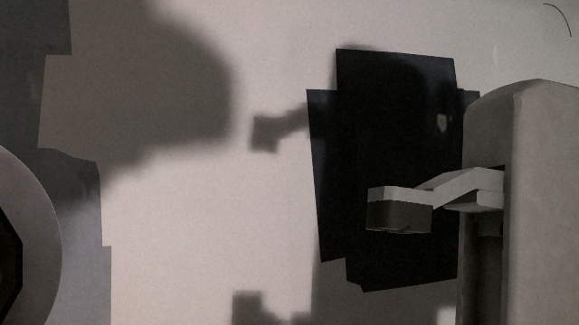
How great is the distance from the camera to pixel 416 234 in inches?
17.23

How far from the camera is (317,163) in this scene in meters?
0.402

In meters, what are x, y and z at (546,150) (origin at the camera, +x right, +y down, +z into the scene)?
(0.093, -0.004, 0.249)

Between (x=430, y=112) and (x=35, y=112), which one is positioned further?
(x=430, y=112)

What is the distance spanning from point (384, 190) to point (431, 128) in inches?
8.95

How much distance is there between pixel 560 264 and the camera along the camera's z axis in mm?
245

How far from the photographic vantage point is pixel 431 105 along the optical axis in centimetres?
45.3

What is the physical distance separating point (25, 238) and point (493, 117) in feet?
0.569

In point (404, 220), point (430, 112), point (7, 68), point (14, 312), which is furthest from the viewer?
point (430, 112)

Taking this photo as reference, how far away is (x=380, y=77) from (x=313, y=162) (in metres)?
0.076

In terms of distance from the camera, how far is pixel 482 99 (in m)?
0.270

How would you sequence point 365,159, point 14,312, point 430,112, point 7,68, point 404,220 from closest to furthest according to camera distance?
point 14,312 → point 404,220 → point 7,68 → point 365,159 → point 430,112

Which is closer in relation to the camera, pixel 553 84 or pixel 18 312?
pixel 18 312

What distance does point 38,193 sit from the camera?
0.170 metres

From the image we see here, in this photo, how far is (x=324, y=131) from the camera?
1.332ft

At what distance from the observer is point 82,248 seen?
325mm

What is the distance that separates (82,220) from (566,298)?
0.699ft

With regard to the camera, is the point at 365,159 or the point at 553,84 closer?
the point at 553,84

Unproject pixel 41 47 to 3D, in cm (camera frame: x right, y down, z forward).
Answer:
(-11.6, -5.4, 32.2)

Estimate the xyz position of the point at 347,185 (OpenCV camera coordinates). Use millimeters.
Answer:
(35, 14, 412)

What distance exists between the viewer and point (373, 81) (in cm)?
42.9

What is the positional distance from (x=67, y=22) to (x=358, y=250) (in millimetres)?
207

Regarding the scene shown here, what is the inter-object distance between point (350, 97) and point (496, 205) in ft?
0.604
